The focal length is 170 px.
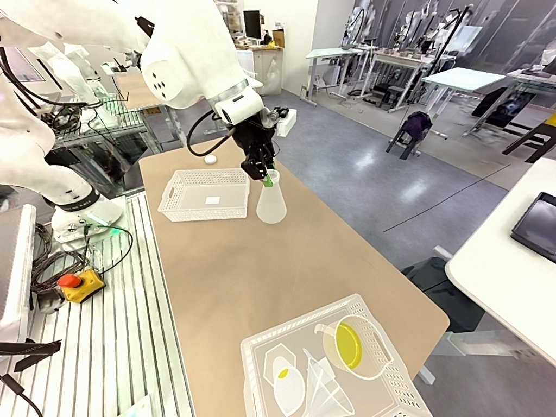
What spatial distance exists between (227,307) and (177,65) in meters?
0.52

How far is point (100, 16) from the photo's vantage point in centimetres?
30.5

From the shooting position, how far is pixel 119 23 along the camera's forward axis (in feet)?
1.07

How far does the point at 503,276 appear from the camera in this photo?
514 mm

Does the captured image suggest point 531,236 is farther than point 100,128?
No

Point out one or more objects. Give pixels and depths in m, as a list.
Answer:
- translucent white conical flask (271, 204): 0.499 m
- graduated measuring cylinder (287, 382): 0.279 m
- clear plastic funnel (321, 398): 0.284 m
- stop switch (68, 284): 0.499 m
- clear beaker (356, 355): 0.363 m

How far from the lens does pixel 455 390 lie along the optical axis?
3.160 ft

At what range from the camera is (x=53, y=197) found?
0.56 metres

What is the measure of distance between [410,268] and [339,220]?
3.363ft

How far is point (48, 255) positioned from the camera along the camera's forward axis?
24.85 inches

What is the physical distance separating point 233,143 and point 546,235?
4.552ft

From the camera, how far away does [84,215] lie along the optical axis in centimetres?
63.2

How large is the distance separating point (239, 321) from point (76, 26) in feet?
2.20

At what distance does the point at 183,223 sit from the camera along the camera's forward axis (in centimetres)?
59.5

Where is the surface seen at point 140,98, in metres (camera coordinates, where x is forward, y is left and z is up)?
(1.487, 1.231, 0.992)

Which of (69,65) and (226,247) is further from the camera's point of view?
(69,65)

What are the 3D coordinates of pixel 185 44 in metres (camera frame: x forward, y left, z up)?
(0.253, 0.140, 0.250)

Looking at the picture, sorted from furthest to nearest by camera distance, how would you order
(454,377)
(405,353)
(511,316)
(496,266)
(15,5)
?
(454,377)
(496,266)
(511,316)
(405,353)
(15,5)
